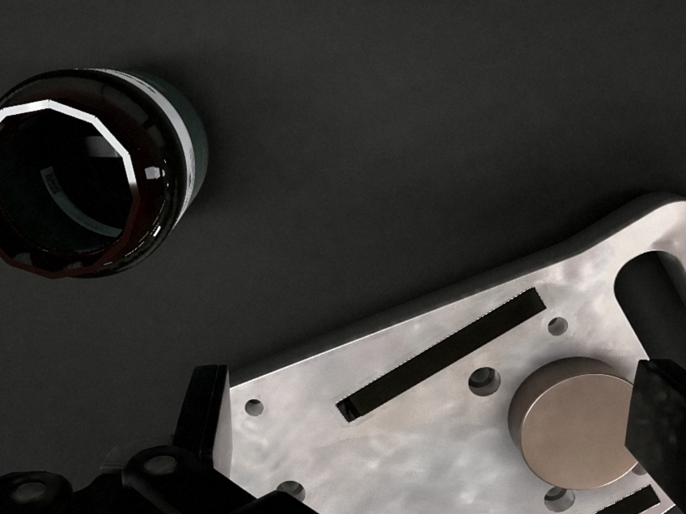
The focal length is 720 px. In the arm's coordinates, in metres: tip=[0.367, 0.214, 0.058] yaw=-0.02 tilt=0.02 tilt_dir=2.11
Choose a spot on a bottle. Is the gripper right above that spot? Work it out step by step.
Bottle: at (96, 160)
Going straight down, the gripper lands at: (354, 236)
Error right in the image: about -0.109 m
Error up in the image: about 0.034 m
Image right, in the arm's axes = (cos(yaw), sin(yaw)) = (cos(-0.02), sin(-0.02)) = (1.000, -0.020)
Image up, in the arm's axes = (-sin(yaw), cos(yaw)) = (0.020, 1.000)
Move = error right * image right + error up * image up = -0.109 * (1.000, -0.020) + 0.034 * (0.020, 1.000) = (-0.108, 0.036) m
Target = tip + move = (0.367, 0.214) + (-0.108, 0.036) = (0.259, 0.250) m
Distance to move = sqrt((-0.108)^2 + 0.036^2) = 0.114 m
Lined up (within 0.02 m)? 0.114 >= 0.02, so no
